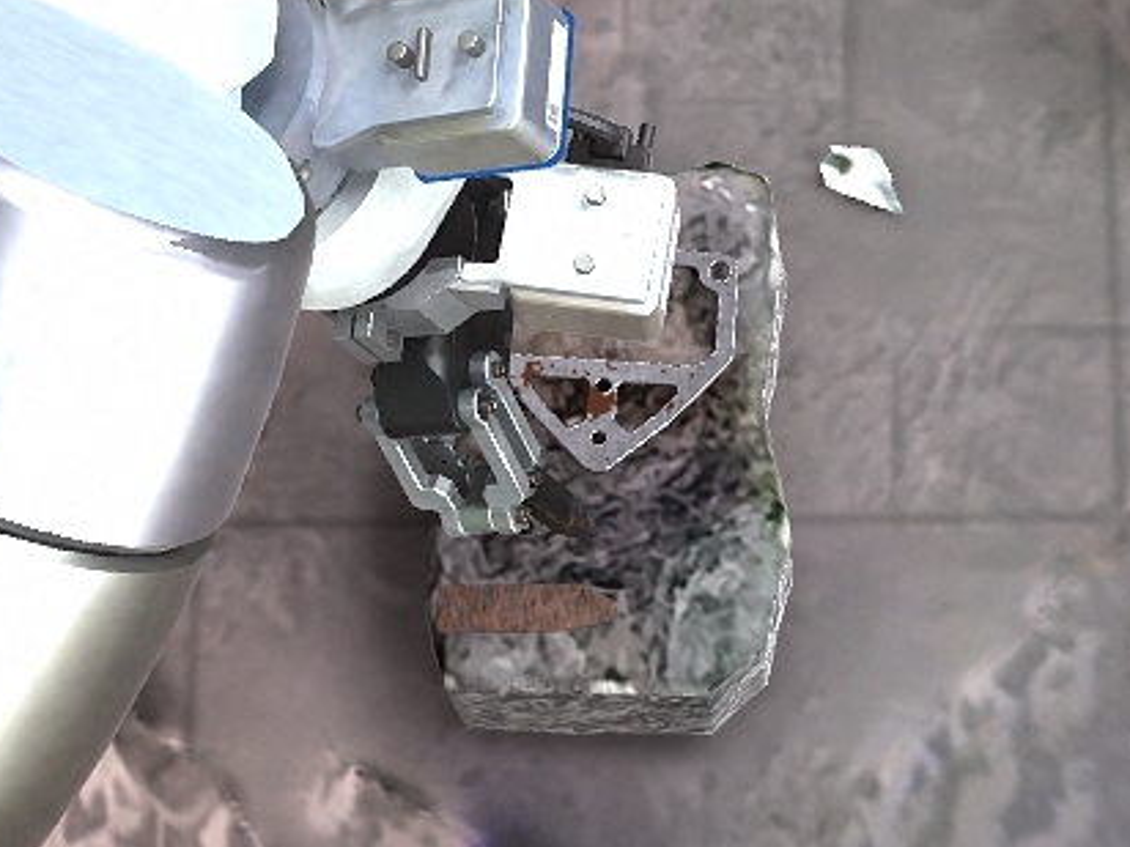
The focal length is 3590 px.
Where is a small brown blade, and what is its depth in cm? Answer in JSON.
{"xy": [547, 598], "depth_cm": 109.9}
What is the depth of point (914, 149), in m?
1.194
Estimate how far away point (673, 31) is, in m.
1.219
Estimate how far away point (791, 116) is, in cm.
120.3
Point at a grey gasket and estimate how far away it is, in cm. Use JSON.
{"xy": [591, 374], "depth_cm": 112.2}
